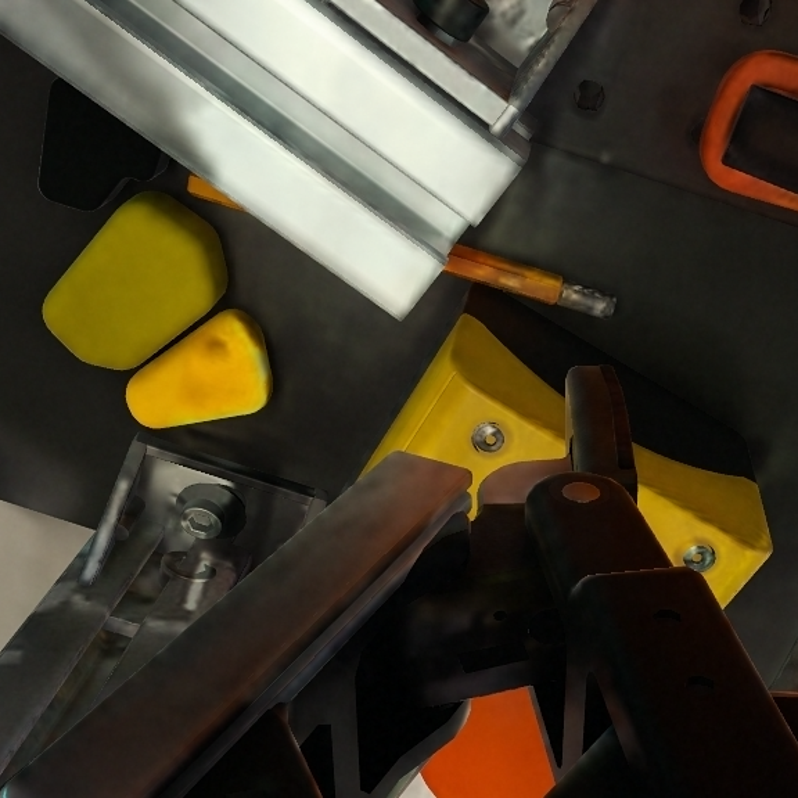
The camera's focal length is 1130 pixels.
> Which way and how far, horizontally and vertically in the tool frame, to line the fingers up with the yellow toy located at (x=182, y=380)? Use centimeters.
Left by 11.0 centimeters; down by 3.4 centimeters
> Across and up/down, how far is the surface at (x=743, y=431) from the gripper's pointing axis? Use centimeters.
Right by 2.5 centimeters; down by 4.7 centimeters
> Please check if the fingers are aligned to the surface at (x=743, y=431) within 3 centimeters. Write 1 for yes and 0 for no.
0
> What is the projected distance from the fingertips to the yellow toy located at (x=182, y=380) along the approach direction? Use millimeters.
90 millimeters
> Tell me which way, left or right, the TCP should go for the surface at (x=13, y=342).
Left
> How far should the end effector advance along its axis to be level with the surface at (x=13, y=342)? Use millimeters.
103 millimeters
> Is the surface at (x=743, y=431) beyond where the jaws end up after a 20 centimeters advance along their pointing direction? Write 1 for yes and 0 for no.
0
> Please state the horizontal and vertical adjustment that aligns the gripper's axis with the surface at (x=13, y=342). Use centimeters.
Left by 15.6 centimeters; down by 3.0 centimeters
